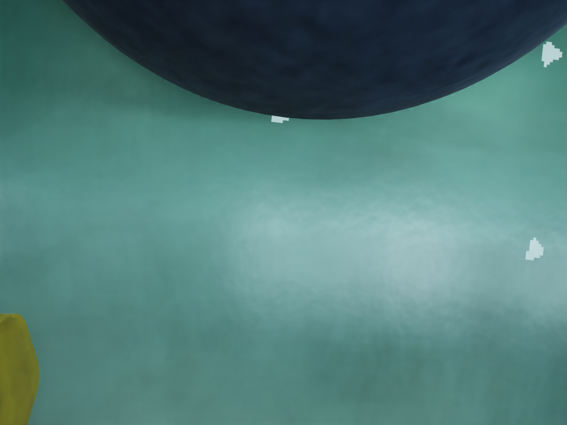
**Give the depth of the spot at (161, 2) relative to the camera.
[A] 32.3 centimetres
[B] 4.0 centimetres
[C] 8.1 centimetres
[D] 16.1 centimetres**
C

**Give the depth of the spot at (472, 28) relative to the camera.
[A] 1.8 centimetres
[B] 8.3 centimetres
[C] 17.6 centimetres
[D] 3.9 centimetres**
B

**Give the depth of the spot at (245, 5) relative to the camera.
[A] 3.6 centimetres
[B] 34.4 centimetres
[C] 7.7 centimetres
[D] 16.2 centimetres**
C

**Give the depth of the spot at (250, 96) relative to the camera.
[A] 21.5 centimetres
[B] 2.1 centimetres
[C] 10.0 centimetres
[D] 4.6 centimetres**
C

